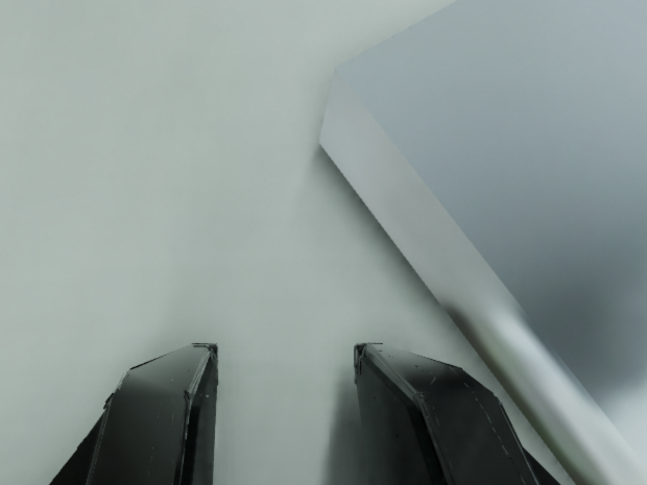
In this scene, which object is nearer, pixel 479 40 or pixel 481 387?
pixel 481 387

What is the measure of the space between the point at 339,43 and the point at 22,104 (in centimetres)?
5.3

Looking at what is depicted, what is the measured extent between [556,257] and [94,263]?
0.064 m

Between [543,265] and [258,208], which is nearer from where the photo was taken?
[543,265]

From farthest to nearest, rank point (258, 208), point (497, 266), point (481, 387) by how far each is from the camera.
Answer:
point (258, 208)
point (497, 266)
point (481, 387)

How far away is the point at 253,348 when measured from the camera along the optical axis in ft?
0.367

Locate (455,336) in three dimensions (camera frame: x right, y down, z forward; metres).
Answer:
(0.019, 0.014, 0.116)

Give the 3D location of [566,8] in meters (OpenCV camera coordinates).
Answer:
(0.034, -0.033, 0.118)

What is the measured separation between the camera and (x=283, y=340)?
113 mm

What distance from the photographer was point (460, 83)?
11.0 centimetres

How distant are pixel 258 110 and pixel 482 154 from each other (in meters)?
0.040

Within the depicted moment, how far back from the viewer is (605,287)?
0.100m

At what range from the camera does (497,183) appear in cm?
10.4

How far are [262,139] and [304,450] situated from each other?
4.9 cm

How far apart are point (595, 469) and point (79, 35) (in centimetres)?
10.2

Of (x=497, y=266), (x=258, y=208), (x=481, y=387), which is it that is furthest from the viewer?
(x=258, y=208)

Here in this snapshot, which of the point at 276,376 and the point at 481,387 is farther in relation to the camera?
the point at 276,376

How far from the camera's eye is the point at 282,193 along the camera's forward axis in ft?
0.403

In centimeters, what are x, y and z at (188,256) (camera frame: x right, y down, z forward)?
(-2.0, 0.2, 11.7)

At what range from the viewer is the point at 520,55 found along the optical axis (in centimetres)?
11.3

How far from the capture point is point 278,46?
0.134m

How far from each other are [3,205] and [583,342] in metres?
0.084

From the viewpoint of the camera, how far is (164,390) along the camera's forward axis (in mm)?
73
